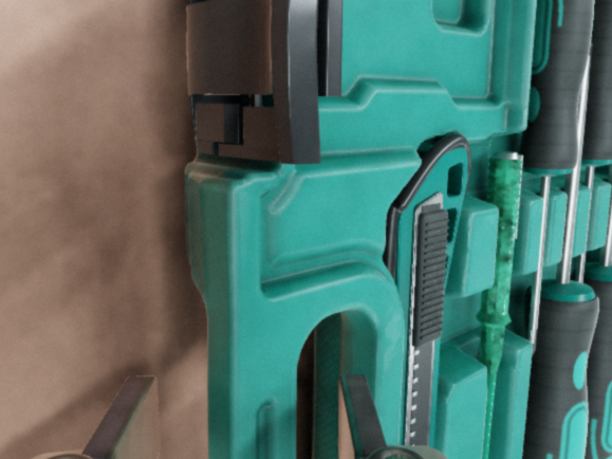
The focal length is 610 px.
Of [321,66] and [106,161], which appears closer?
[321,66]

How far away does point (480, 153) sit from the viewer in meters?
0.22

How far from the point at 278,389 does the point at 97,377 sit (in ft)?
0.16

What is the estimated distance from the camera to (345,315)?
6.76 inches

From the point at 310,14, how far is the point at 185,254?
85mm

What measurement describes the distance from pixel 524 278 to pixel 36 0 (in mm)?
222

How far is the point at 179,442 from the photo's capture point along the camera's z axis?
177 millimetres

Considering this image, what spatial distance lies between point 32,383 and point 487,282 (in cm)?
14.4

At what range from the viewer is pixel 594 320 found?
0.813 ft

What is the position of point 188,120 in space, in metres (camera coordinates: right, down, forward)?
(-0.031, -0.029, 0.163)

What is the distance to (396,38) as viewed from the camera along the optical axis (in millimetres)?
178

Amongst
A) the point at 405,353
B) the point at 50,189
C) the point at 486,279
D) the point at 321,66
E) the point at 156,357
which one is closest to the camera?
the point at 321,66

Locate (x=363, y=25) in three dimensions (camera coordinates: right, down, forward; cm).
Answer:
(1.6, -5.6, 16.8)

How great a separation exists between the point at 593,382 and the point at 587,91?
0.13 meters

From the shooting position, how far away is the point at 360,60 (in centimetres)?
16.9

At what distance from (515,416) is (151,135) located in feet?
0.58

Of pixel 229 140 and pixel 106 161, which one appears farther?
pixel 106 161

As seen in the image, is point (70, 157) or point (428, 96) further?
point (428, 96)

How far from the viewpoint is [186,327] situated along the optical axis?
0.17 m

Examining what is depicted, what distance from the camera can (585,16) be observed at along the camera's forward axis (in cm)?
21.3

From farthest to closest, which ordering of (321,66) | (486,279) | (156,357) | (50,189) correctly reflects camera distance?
(486,279)
(156,357)
(50,189)
(321,66)

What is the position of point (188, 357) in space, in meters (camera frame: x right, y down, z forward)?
(-0.033, 0.037, 0.175)

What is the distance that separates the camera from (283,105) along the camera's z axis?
10.5 centimetres
